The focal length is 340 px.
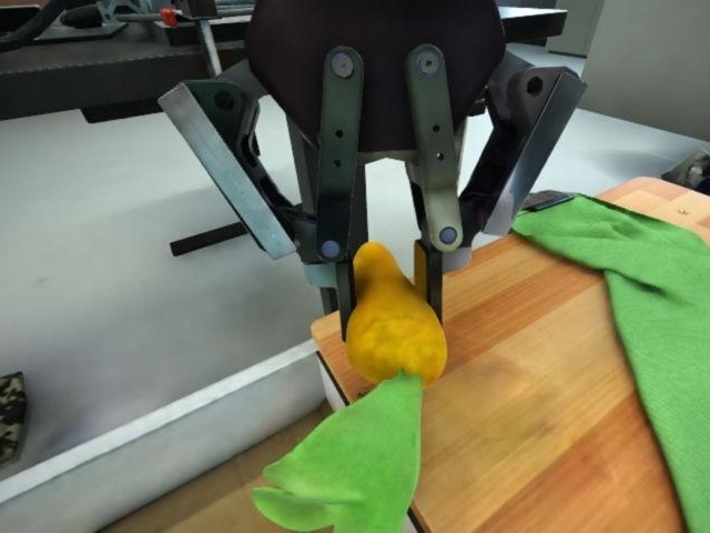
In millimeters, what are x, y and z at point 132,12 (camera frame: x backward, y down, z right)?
(-348, -248, -216)

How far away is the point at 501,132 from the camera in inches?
5.21

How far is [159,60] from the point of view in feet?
0.82

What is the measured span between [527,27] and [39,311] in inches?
55.50

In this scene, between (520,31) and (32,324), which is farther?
(32,324)

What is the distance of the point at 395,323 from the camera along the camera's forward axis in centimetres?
12.0

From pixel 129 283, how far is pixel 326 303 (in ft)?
2.84

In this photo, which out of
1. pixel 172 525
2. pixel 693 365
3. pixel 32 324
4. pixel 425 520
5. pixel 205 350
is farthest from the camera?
pixel 32 324

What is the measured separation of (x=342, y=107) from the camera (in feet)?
0.34

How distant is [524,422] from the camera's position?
0.16 meters

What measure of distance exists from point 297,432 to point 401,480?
0.555 ft

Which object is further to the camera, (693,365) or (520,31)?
(520,31)

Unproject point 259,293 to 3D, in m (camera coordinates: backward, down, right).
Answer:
(-1.086, 0.084, -0.295)

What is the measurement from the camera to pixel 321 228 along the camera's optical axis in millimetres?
121

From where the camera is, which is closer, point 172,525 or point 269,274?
point 172,525

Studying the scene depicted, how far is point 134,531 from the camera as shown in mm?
214

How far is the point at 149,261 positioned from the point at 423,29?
1.37 m

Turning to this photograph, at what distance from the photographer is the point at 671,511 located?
13.2 centimetres

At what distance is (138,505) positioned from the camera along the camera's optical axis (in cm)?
22.1

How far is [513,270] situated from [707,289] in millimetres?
125

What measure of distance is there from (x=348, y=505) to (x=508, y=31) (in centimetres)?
47.3

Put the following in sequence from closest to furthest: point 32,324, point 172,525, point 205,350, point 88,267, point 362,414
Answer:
point 362,414 < point 172,525 < point 205,350 < point 32,324 < point 88,267

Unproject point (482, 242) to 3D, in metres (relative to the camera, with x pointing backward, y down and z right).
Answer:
(-1.216, -0.088, 0.466)
